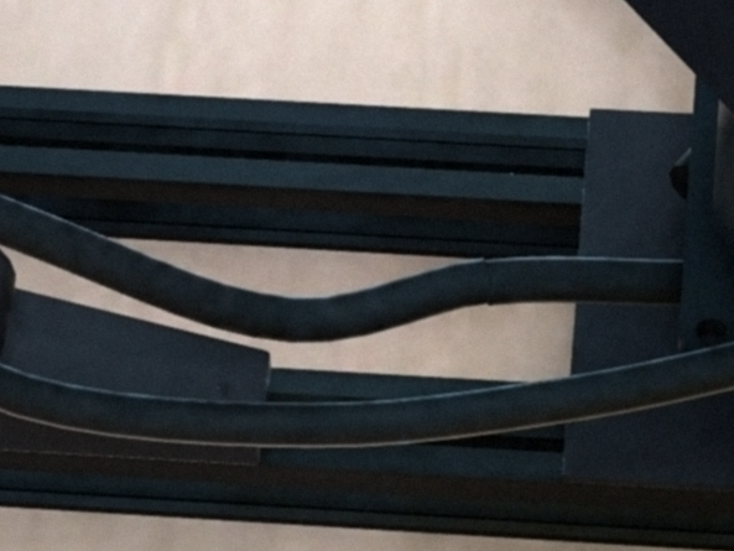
* **camera range to the surface at (258, 170) (m):** 0.628
* **camera range to the surface at (657, 494) (m):** 0.586
* **camera range to the surface at (373, 218) (m):** 0.638
* **camera range to the surface at (264, 518) (m):** 0.601
* **camera range to the surface at (367, 244) (m):** 0.636
* **camera range to the surface at (263, 523) (m):** 0.603
